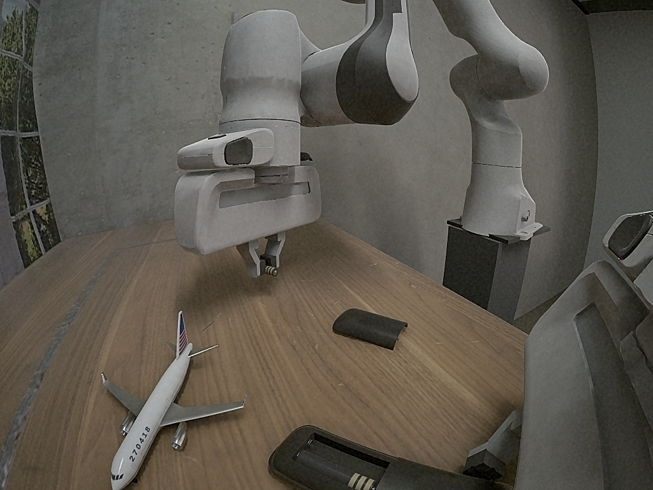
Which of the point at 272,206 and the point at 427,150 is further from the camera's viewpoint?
the point at 427,150

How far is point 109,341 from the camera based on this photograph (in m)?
0.248

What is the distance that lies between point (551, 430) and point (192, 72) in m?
0.956

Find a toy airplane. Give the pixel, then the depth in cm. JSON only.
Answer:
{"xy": [158, 411], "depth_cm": 15.4}

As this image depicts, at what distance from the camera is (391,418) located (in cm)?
17.5

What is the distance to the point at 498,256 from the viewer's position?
1.700 feet

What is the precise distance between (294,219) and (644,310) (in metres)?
0.332

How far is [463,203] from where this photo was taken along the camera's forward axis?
1192 millimetres

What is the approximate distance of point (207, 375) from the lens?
0.715 feet

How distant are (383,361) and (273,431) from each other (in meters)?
0.108

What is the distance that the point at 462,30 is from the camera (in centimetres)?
43.0

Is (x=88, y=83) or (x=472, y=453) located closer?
(x=472, y=453)

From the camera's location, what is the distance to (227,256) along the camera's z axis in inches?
19.22

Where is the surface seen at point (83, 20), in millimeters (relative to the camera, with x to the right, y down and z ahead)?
(-721, -666, 502)

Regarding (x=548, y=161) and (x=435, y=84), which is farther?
(x=548, y=161)

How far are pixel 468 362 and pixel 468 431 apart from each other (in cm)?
7.5

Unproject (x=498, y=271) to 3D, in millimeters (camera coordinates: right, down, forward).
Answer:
(343, 53, 531)

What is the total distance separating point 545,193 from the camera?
145.6 cm
